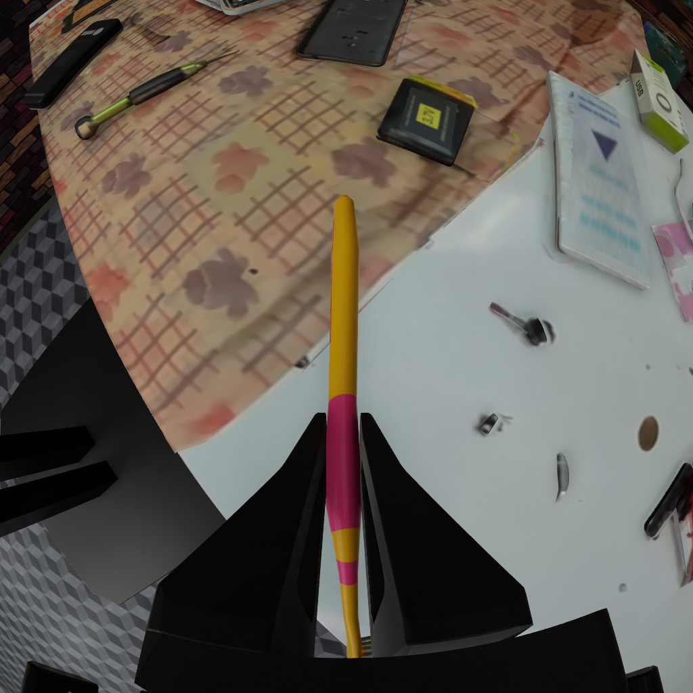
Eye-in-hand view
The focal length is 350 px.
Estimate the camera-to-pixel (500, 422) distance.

16.4 cm

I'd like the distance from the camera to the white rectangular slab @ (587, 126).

17.8 cm

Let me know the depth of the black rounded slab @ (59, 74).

17.3 cm

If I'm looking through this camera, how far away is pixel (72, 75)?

18.4 cm

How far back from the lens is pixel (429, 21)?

19.8 cm

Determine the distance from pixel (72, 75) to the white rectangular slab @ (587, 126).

43.9 cm

